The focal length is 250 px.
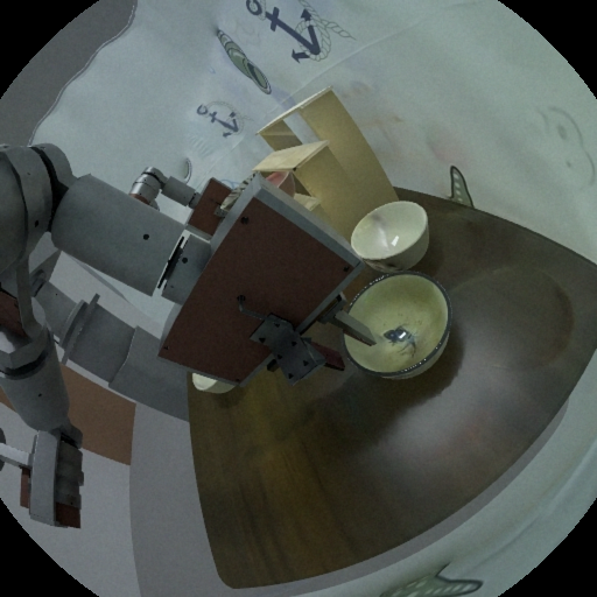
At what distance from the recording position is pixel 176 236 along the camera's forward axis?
12.8 cm

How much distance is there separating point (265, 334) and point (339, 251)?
0.076m

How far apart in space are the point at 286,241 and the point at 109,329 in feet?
1.853

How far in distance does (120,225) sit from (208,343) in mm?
100

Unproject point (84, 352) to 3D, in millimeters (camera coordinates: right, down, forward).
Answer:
(-493, 125, 410)

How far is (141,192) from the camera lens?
445 millimetres

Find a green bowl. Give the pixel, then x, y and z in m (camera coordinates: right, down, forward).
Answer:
(393,316), at (0.109, 0.021, 0.269)

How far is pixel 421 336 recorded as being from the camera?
237mm

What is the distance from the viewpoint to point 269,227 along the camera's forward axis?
0.125m

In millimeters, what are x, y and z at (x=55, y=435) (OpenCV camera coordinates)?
(-291, 164, 158)

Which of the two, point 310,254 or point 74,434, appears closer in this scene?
point 310,254

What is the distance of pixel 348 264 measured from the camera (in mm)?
150

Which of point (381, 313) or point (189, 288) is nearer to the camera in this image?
point (189, 288)

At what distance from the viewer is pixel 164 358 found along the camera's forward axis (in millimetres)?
170

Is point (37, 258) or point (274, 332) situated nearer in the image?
point (274, 332)

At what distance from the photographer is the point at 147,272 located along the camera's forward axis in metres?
0.121

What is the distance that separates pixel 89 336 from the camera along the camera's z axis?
40.2cm
